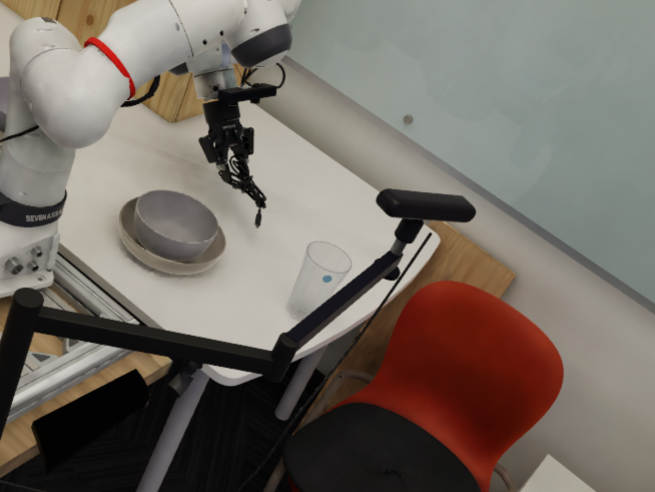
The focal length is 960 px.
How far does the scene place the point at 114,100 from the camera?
1375mm

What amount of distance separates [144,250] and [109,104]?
492 mm

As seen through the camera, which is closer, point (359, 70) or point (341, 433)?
point (341, 433)

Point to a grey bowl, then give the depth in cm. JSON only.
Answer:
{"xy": [156, 218], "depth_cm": 195.3}

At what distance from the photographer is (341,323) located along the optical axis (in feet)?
6.412

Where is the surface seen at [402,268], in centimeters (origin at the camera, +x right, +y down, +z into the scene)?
(17.2, 5.1, 221.7)

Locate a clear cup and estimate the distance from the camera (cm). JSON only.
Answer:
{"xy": [326, 257], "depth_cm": 190.4}

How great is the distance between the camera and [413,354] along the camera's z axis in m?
2.256

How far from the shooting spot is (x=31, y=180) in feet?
4.767

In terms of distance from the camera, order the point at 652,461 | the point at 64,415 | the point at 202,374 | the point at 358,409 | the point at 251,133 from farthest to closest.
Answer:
the point at 652,461 → the point at 358,409 → the point at 251,133 → the point at 202,374 → the point at 64,415

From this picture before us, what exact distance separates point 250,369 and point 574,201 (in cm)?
127.7

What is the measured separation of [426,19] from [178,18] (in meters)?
1.027

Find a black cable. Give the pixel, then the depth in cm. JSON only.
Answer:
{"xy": [244, 184], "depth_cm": 201.6}

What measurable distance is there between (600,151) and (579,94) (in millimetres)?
138

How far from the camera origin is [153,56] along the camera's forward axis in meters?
1.402

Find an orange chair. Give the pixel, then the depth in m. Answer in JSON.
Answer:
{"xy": [409, 439], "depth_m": 2.222}

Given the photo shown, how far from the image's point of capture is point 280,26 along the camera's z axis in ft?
4.999

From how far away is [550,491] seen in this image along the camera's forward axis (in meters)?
2.319

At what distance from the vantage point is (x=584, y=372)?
240.2 centimetres

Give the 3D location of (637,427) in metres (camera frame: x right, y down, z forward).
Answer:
(0.762, 0.446, 2.376)

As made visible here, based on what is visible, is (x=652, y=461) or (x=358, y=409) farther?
(x=652, y=461)
